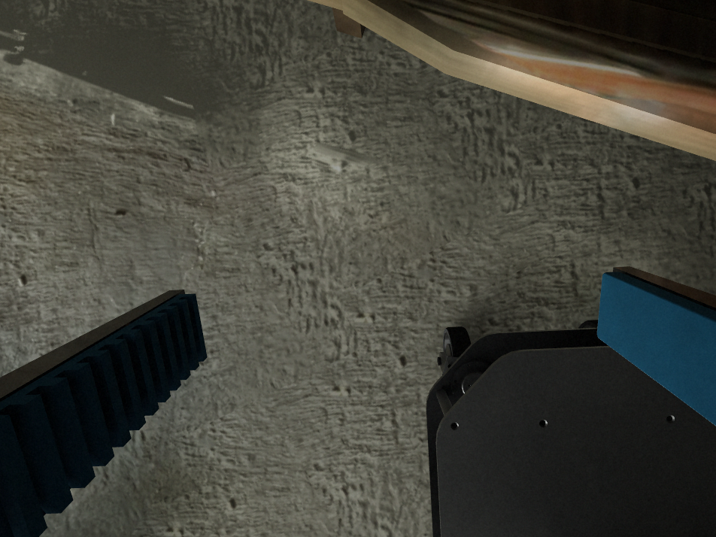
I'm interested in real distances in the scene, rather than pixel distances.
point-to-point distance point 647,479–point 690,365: 72.7 cm
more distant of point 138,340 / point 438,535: Point 438,535
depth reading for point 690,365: 5.8 cm
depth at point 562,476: 58.1 cm
